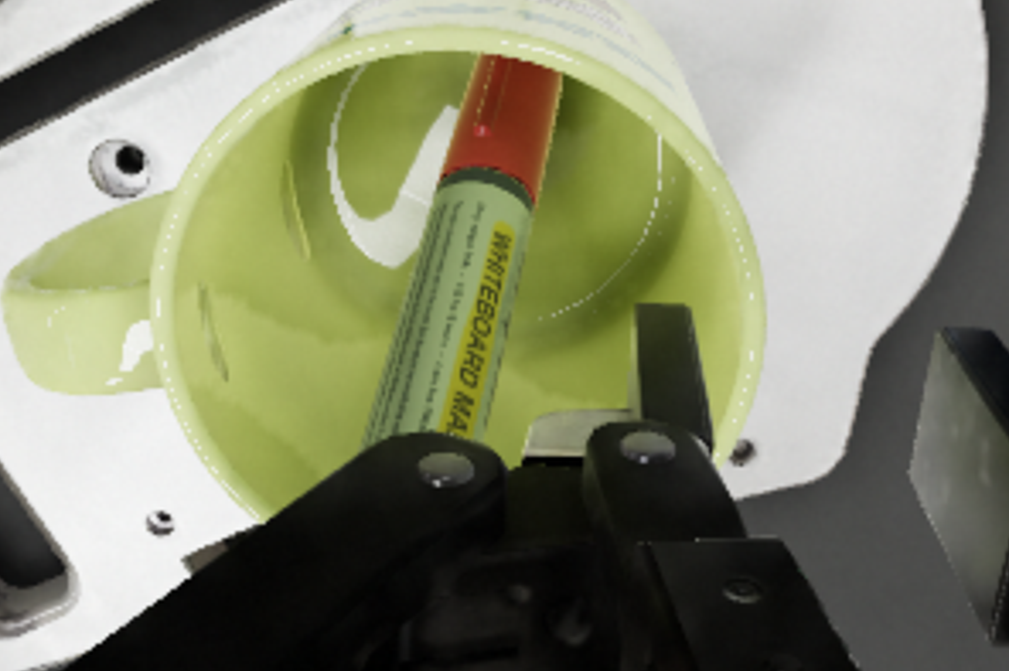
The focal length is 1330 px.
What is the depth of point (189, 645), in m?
0.090
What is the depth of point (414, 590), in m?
0.105
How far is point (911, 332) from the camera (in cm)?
30.7
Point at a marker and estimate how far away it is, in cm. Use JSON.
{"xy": [448, 328], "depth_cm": 20.3}
